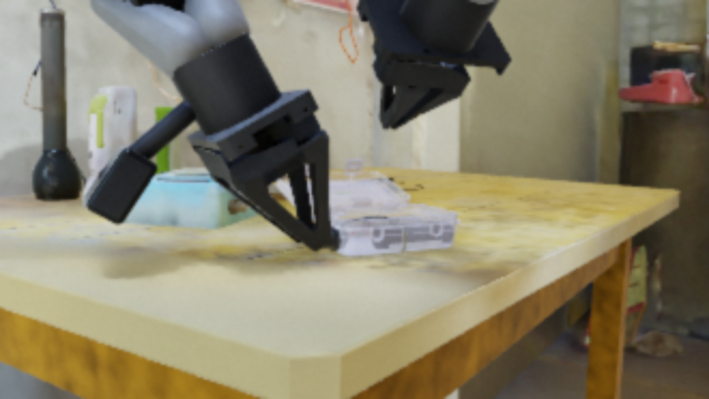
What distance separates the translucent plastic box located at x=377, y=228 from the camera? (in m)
0.441 m
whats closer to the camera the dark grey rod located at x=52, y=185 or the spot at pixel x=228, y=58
the spot at pixel x=228, y=58
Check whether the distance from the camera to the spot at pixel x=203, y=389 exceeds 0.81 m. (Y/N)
N
